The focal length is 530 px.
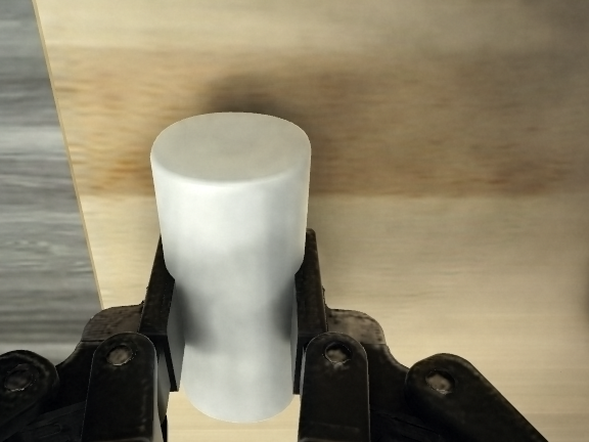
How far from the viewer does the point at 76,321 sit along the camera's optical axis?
1.395 meters

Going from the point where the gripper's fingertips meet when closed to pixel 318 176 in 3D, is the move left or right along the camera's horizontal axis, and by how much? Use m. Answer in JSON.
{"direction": "right", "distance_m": 0.022}

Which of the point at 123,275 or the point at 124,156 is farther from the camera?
the point at 123,275

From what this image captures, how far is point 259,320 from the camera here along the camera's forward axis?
12.3 centimetres

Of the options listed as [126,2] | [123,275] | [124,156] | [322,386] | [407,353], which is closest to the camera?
[322,386]

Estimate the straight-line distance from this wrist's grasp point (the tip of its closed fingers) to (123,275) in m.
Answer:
0.045

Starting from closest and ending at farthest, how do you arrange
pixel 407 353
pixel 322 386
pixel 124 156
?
pixel 322 386, pixel 124 156, pixel 407 353

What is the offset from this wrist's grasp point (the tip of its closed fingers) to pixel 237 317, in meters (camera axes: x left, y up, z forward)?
(-0.003, -0.013, -0.024)

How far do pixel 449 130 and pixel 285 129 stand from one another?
4.9 cm

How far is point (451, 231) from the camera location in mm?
165

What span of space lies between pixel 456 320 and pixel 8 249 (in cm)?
127.6

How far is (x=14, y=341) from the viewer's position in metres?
1.424

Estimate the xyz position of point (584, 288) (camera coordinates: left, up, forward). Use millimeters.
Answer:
(-96, -22, 184)

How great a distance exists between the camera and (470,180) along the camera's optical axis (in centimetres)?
15.4

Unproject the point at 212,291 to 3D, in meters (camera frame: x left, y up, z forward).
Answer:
(0.018, -0.015, 0.117)

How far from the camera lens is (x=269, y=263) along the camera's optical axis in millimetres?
114

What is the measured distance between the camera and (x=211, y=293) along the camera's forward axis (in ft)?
0.384

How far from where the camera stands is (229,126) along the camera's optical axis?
119 millimetres

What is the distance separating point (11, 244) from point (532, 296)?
1279mm

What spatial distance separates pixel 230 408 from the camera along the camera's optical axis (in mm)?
143

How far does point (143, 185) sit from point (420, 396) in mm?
92

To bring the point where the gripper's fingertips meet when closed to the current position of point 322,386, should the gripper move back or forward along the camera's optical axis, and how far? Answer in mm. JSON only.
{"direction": "back", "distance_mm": 49}

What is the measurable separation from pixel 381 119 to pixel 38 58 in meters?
1.005

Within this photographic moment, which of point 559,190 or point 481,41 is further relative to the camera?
point 559,190

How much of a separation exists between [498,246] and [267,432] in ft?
0.404

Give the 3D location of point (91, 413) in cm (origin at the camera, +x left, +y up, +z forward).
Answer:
(3.4, -3.3, 8.9)

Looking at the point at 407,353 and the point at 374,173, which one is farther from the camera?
the point at 407,353
